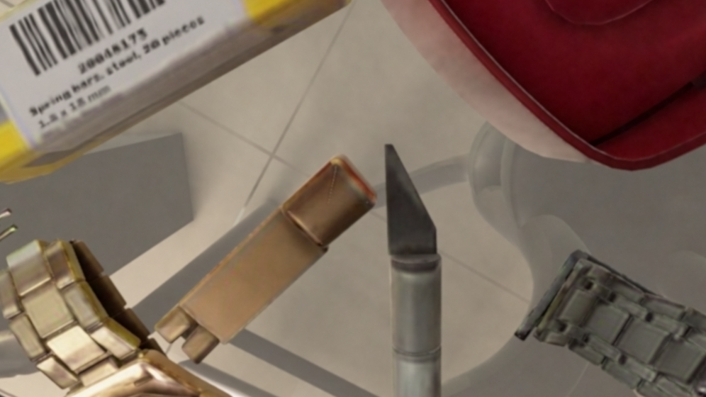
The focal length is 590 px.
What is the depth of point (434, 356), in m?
0.144
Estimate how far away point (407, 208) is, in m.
0.139
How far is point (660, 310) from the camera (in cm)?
14.2
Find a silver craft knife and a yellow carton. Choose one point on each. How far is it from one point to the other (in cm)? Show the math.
Silver craft knife: pixel (417, 245), depth ≈ 14.2 cm
Yellow carton: pixel (109, 76), depth ≈ 11.4 cm
Difference across the image ≈ 6.9 cm
Depth difference = 14.2 - 11.4 = 2.8 cm
Straight-line distance = sqrt(difference across the image^2 + depth difference^2) = sqrt(6.9^2 + 2.8^2) = 7.4 cm
